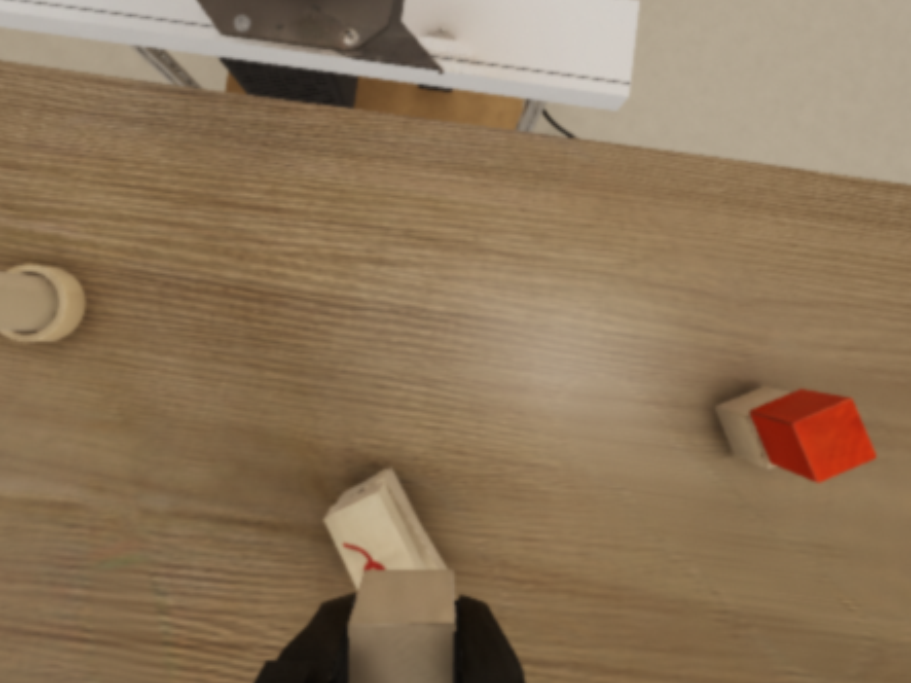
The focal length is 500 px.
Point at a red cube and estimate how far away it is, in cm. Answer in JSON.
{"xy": [823, 445], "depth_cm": 21.8}
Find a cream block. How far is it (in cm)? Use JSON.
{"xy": [381, 636], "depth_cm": 13.4}
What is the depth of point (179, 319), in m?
0.278
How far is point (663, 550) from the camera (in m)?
0.274
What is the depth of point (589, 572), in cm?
27.3
